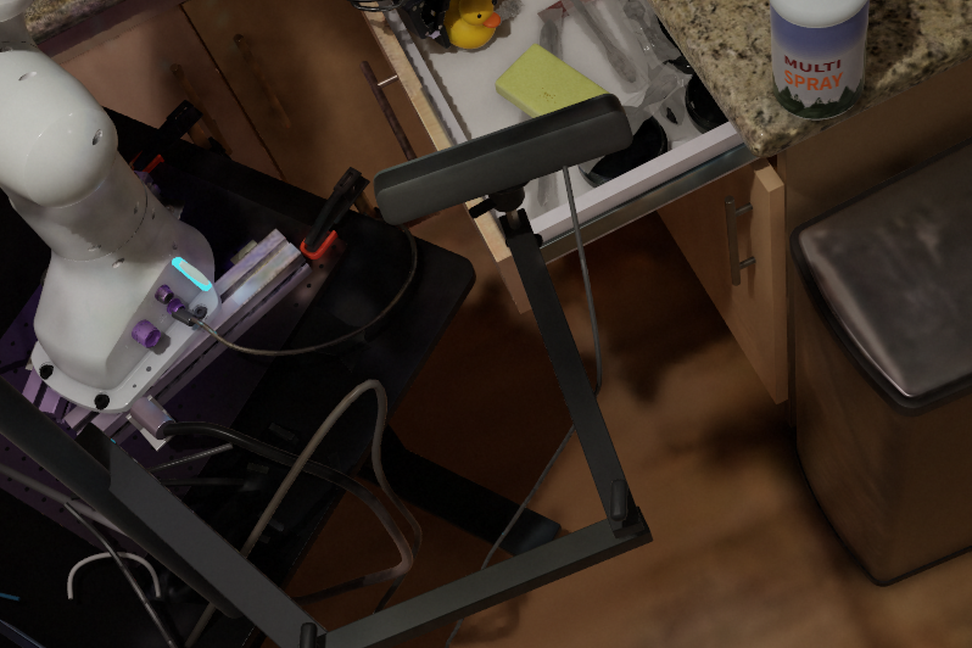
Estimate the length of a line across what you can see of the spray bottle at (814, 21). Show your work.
True span ≈ 8.0 cm
Edges: (771, 21), (868, 21)
Span in pixels = 868 - 771 = 97 px
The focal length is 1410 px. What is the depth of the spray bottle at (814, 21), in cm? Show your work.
Depth = focal length * true span / span in pixels = 1410 * 8.0 / 97 = 116.3 cm
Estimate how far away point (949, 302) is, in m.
1.403
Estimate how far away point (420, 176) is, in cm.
93.5
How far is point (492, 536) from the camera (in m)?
2.021
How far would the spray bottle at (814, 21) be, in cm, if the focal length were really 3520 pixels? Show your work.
Depth = focal length * true span / span in pixels = 3520 * 8.0 / 97 = 290.3 cm
